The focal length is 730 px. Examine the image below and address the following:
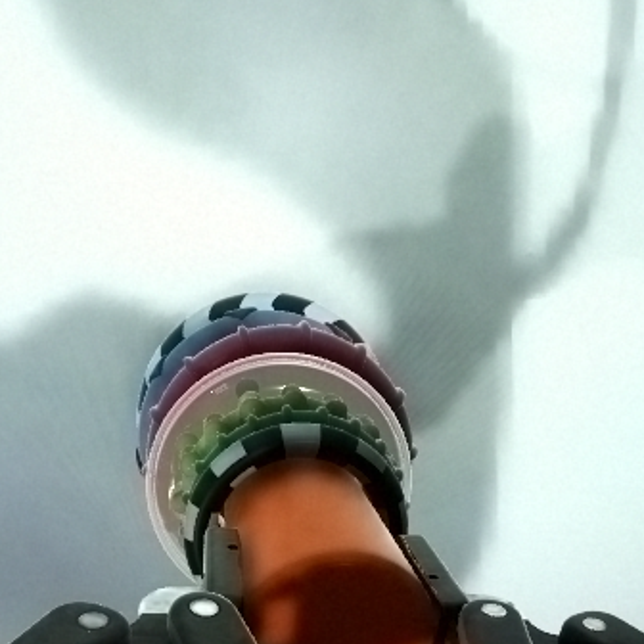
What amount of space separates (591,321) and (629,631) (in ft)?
0.831

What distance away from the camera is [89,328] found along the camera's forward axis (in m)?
0.312

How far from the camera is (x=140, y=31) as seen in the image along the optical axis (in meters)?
0.299

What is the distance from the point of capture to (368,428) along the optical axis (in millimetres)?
203

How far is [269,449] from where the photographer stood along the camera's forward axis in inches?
6.98

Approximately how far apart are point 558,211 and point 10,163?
253mm

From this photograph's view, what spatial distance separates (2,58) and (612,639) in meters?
0.311

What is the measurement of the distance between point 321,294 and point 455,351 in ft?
0.228

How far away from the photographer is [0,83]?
291mm

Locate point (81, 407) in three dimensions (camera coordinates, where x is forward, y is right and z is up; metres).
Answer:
(0.316, -0.108, -0.038)

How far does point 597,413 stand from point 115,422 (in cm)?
23.9

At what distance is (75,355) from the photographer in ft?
1.024

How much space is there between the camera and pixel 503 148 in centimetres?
33.3

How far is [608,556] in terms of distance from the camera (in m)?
0.374

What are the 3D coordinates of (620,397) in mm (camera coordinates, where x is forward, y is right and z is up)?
(361, 156, -35)

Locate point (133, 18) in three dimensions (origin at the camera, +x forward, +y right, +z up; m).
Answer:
(0.298, -0.077, 0.136)

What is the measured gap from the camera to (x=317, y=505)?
0.150m
